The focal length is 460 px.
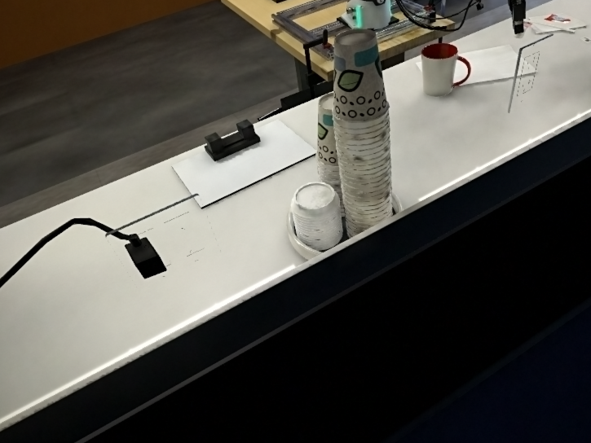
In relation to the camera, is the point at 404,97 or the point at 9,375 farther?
the point at 404,97

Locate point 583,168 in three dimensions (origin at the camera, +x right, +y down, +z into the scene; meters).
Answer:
(0.635, -0.116, 1.005)

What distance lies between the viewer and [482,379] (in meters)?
1.511

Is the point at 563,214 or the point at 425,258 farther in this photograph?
the point at 563,214

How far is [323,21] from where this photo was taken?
202.4cm

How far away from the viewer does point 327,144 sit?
2.656ft

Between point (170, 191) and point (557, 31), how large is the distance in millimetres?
1236

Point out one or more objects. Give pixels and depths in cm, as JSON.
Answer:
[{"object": "flat white board", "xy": [241, 164], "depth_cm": 110.5}, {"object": "white paper napkin", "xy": [575, 23], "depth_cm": 139.0}, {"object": "white mug", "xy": [440, 75], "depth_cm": 115.8}]

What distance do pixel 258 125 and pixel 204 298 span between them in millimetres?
566

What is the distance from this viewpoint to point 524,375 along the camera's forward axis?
4.971 ft

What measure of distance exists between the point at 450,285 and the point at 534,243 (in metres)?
0.269

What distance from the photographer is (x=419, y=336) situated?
42.32 inches

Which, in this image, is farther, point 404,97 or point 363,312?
point 404,97

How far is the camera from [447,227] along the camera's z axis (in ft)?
2.798

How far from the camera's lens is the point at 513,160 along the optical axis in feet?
2.740

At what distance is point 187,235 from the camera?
96.0cm

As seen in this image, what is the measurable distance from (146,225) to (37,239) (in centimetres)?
24.6

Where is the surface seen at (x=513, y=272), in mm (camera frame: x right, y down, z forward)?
(541, 127, 1136)
